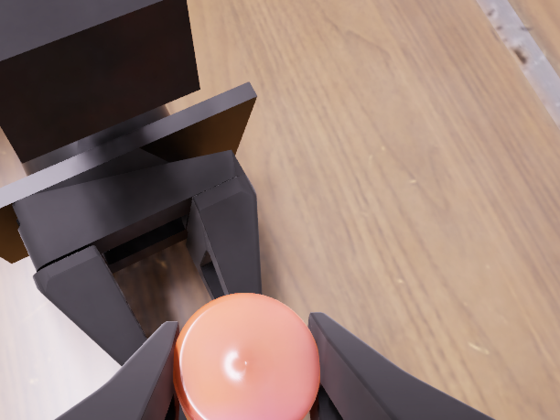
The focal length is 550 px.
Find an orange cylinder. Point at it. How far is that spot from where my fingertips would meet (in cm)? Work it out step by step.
Where the fingertips would meet: pixel (242, 343), depth ≈ 11.2 cm
Orange cylinder: pixel (229, 356), depth ≈ 9.7 cm
Forward = object depth - fingertip depth = 9.7 - 11.2 = -1.5 cm
Right of the fingertips ≈ -0.3 cm
Down from the fingertips ≈ -0.1 cm
Distance = sqrt(forward^2 + right^2 + down^2) = sqrt((-1.5)^2 + (-0.3)^2 + (-0.1)^2) = 1.5 cm
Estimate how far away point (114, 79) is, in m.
0.111
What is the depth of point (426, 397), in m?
0.067
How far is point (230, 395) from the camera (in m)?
0.094
